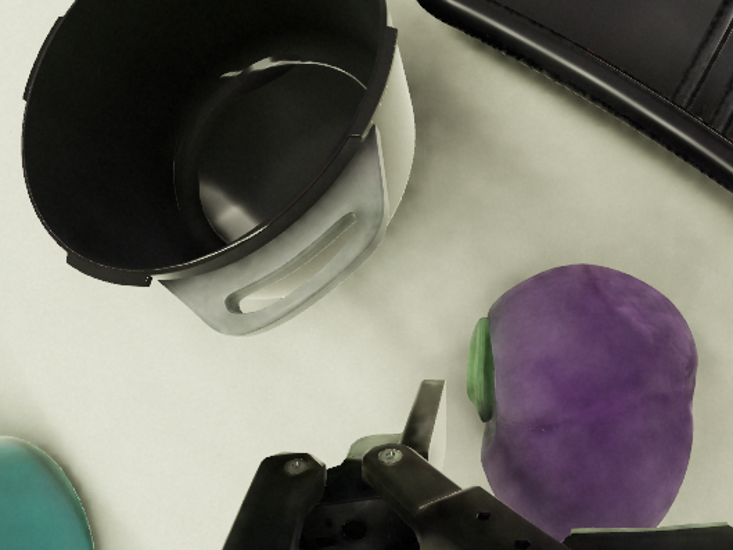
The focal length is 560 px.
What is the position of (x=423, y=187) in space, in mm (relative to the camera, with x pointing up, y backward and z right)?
(32, -204, 20)

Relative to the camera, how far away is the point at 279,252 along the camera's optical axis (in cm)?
12.7

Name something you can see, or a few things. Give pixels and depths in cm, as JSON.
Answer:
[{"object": "purple toy vegetable", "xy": [571, 370], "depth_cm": 13.3}, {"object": "saucepan", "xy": [277, 99], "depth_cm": 22.0}]

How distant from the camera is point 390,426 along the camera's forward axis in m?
0.199

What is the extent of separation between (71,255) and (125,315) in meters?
0.101

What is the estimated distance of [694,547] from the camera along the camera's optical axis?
0.075m

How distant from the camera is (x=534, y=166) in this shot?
19.6 centimetres

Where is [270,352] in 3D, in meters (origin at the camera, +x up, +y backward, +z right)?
(-0.029, -0.212, -0.037)

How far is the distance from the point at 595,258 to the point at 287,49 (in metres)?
0.147

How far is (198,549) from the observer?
0.213m

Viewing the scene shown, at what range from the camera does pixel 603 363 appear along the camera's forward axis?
5.15 inches

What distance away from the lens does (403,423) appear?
19.8cm

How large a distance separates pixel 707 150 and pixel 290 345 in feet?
0.531

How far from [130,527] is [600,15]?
292 millimetres

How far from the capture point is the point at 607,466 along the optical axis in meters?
0.124
